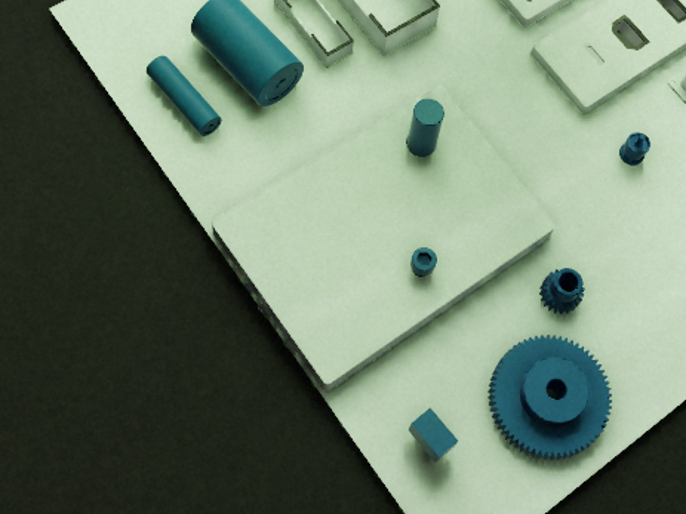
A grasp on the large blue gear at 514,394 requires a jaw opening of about 6.2 centimeters.
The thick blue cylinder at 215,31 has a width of 3.2 centimeters.
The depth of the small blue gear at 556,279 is 53.9 centimeters.
